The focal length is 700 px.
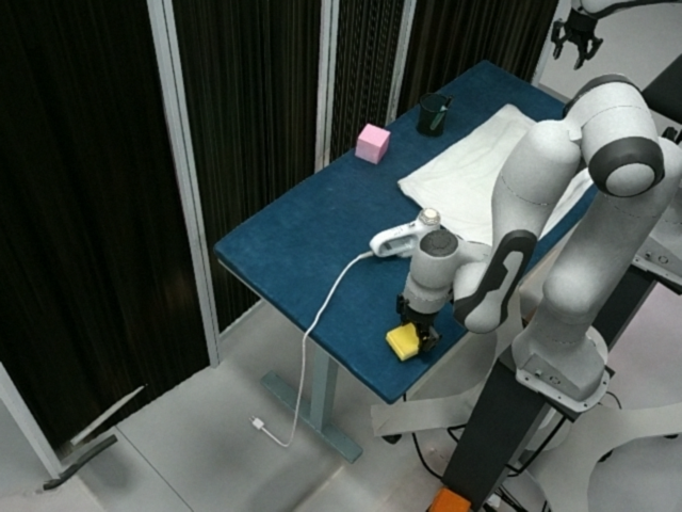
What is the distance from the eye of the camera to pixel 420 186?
189.4cm

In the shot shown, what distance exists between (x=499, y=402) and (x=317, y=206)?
26.74 inches

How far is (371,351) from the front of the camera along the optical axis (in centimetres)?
156.9

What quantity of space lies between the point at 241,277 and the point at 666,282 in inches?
41.79

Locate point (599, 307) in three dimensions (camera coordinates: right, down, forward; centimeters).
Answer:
(51.5, 10.3, 138.6)

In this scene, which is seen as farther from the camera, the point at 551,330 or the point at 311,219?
the point at 311,219

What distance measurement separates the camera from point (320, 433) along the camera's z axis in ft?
7.177

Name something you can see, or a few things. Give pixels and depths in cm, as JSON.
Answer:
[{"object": "white handheld steamer", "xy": [392, 240], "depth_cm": 168.6}, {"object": "yellow sponge", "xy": [399, 337], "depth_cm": 154.8}, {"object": "pink cube", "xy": [369, 140], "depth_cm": 192.3}, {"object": "black mesh pen holder", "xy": [424, 126], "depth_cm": 203.3}]

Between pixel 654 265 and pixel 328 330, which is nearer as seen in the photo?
pixel 328 330

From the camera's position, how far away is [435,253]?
1.288 metres

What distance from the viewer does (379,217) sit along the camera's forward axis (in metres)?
1.836

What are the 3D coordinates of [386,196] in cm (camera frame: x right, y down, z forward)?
(12.3, -16.0, 188.5)

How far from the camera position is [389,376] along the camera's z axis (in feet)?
5.025

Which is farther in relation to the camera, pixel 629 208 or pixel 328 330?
pixel 328 330

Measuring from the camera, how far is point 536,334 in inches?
58.11

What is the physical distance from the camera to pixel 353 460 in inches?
84.17

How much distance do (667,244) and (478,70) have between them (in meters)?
0.880

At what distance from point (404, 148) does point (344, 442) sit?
92.1 centimetres
